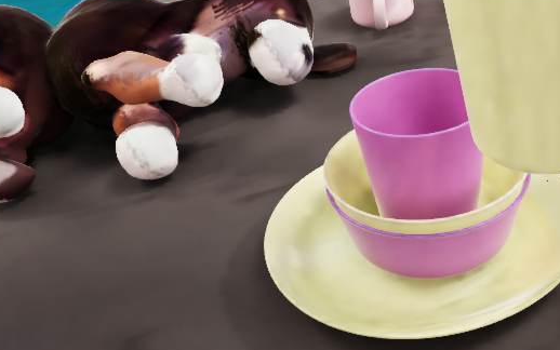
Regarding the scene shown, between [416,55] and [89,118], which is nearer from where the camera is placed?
[89,118]

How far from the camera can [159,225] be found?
0.485m

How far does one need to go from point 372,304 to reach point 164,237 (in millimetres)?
172

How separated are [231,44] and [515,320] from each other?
35.0 centimetres

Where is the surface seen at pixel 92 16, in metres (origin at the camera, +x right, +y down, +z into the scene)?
(-0.161, -0.136, 0.557)

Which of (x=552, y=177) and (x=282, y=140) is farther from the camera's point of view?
(x=282, y=140)

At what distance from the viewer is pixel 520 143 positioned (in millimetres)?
243

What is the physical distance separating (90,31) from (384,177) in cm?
31.6

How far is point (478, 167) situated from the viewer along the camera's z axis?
0.354 meters

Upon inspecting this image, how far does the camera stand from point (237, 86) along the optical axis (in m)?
0.652

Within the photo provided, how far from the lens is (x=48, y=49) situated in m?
0.571

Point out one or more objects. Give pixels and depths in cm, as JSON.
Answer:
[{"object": "purple bowl", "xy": [391, 250], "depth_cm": 35.8}]

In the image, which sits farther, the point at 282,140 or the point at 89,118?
the point at 89,118

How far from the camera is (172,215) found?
49.1 centimetres

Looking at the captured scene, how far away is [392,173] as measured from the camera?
0.348 meters

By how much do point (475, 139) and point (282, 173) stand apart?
25.2 cm

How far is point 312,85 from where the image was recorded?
2.032 feet

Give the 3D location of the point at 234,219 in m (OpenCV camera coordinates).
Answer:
(-0.033, 0.033, 0.471)
